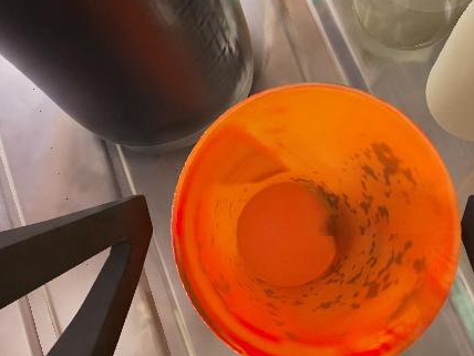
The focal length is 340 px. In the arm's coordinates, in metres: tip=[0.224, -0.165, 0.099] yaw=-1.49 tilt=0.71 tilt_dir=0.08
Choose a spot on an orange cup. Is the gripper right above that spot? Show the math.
Orange cup: at (289, 261)
Going straight down, the gripper lands at: (298, 230)
Gap right in the picture ~ -0.006 m
Gap up in the picture ~ -0.019 m
Picture right, in the arm's axes = (cos(yaw), sin(yaw)) = (cos(-1.49), sin(-1.49)) = (0.081, -0.997)
Picture up, in the arm's axes = (-sin(yaw), cos(yaw)) = (0.997, 0.081)
Move = gap right * picture right + gap up * picture up = -0.006 * (0.081, -0.997) + (-0.019) * (0.997, 0.081) = (-0.019, 0.004) m
New position = tip + move = (0.224, -0.165) + (-0.019, 0.004) = (0.205, -0.161) m
Distance to move = sqrt((-0.019)**2 + 0.004**2) = 0.019 m
Lined up (within 0.02 m)? 0.019 < 0.02, so yes
